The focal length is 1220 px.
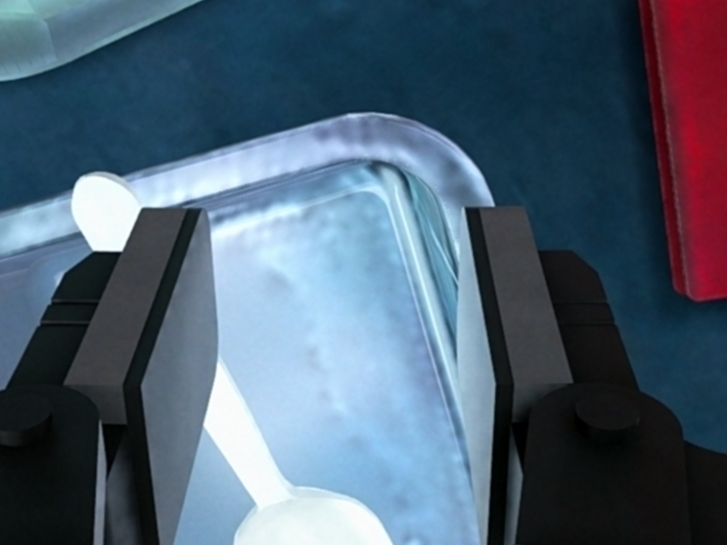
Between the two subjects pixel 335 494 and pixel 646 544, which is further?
pixel 335 494

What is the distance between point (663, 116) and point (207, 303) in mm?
142

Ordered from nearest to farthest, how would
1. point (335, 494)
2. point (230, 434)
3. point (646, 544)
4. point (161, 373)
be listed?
point (646, 544), point (161, 373), point (230, 434), point (335, 494)

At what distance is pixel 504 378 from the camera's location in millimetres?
103

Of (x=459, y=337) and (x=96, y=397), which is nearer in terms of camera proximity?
(x=96, y=397)

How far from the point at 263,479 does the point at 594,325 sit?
0.136 m

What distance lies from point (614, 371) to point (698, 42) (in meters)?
0.142

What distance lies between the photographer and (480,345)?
0.379 ft

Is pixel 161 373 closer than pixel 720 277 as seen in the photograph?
Yes

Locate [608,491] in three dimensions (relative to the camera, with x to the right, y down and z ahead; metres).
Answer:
(0.018, 0.016, 0.089)

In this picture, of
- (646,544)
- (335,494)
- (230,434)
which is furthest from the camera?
(335,494)

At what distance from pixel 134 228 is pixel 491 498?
0.155 feet

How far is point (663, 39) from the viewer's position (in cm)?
23.5

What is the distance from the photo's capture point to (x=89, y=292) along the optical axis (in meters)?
0.124

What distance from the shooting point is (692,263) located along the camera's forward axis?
0.245 m

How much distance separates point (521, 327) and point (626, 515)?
0.027 m

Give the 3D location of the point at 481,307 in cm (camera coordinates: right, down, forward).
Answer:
(1.1, 0.3, 11.4)

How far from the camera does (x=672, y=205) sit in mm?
252

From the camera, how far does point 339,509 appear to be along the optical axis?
10.29 inches

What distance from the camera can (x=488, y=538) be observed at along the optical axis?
0.111 meters

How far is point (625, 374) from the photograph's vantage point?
0.110 m

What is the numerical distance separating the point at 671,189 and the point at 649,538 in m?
0.176

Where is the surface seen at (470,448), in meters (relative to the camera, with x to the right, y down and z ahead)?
(0.011, 0.018, 0.126)
